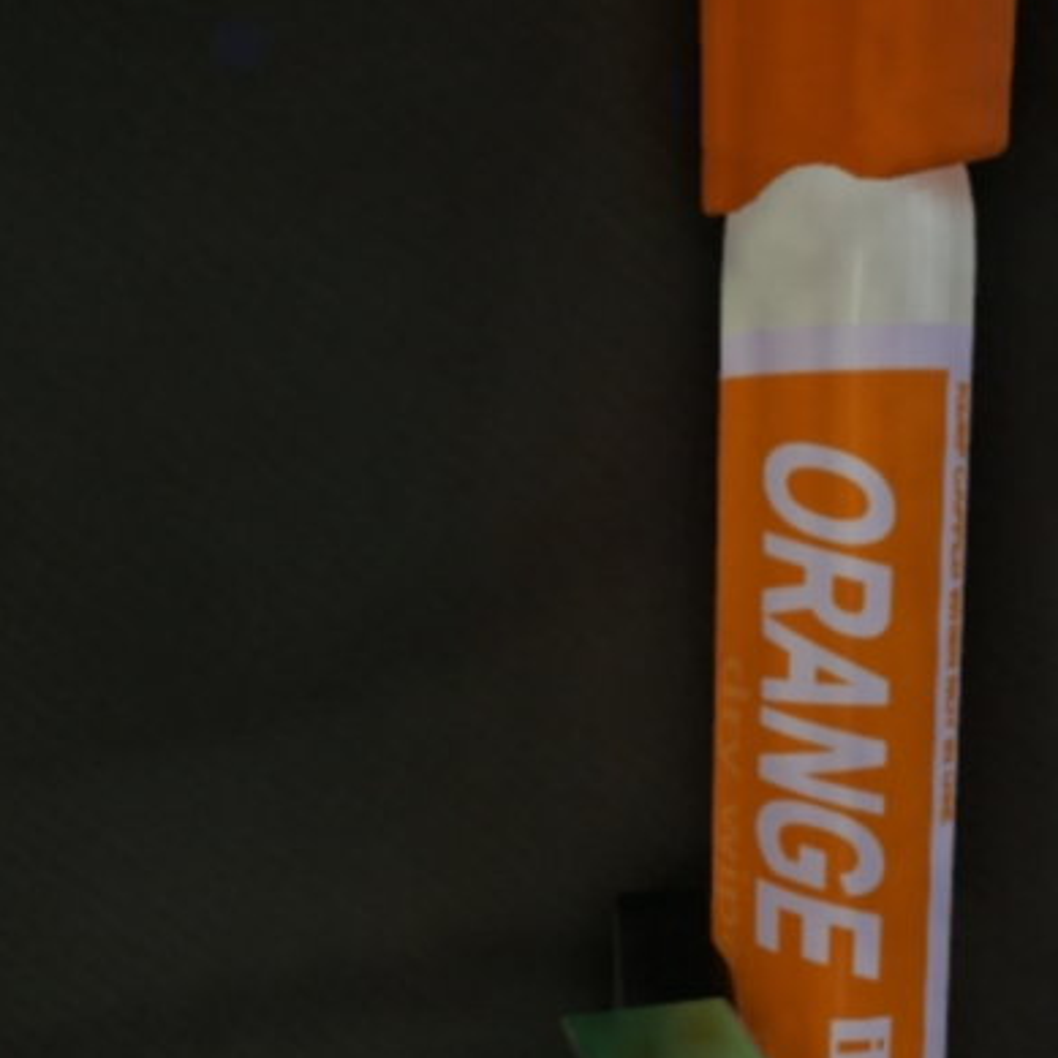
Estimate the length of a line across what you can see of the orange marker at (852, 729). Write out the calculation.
Actual span ≈ 1.6 cm
Endpoints: (715, 725), (956, 733)
Span in pixels = √((956 - 715)² + (733 - 725)²) = 241 px
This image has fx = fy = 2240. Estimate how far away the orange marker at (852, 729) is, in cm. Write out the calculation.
Distance from the camera = focal length · actual span / span in pixels = 2240 · 1.6 / 241 = 14.9 cm
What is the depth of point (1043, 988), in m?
0.166
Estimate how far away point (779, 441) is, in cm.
13.9
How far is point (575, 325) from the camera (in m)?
0.151
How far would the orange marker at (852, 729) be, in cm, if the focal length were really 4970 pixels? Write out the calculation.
Distance from the camera = focal length · actual span / span in pixels = 4970 · 1.6 / 241 = 33.0 cm
